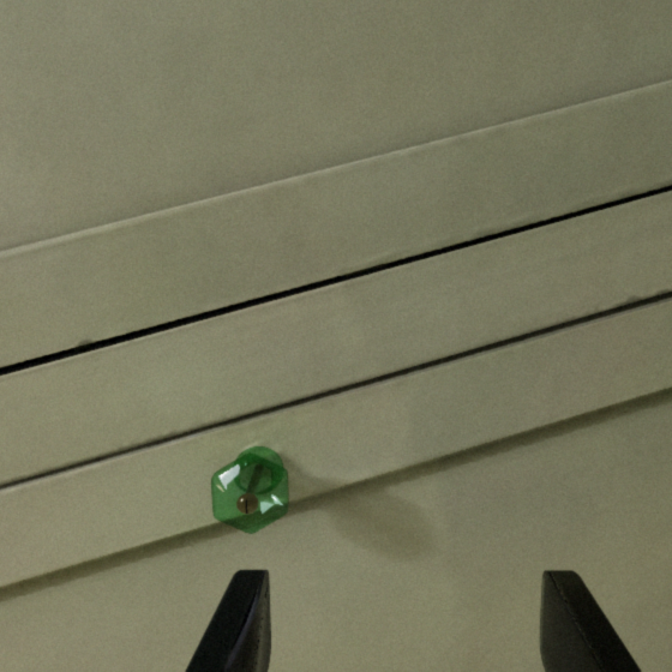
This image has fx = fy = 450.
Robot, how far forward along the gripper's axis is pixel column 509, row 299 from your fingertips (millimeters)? 109 millimeters along the approach axis.
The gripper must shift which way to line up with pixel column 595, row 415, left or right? right
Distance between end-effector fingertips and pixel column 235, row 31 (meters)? The fingertips are 0.202 meters from pixel column 235, row 31.
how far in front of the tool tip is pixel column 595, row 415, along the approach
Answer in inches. Close to 4.8 inches.
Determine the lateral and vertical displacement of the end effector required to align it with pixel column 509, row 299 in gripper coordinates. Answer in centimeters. Shift 5.2 centimeters to the right and 6.0 centimeters up.
